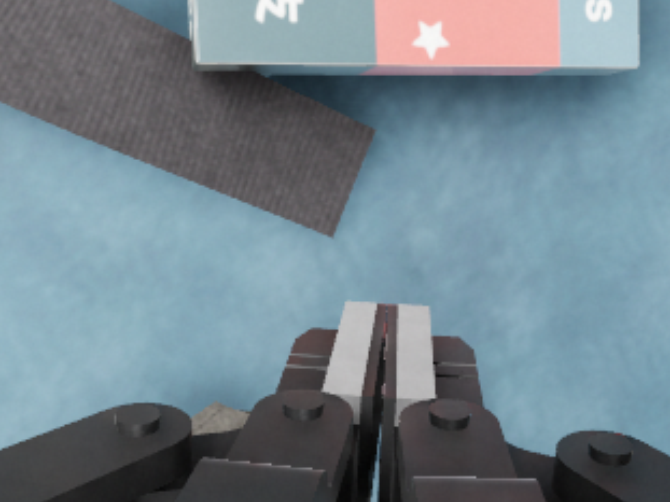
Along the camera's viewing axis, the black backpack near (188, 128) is 8.2 in out.
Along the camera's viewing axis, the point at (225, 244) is 8.5 in out.
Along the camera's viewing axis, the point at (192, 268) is 8.5 in out.
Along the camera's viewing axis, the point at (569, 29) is 8.1 in out.
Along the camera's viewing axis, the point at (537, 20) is 8.0 in out.
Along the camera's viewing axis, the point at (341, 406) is 4.6 in out.
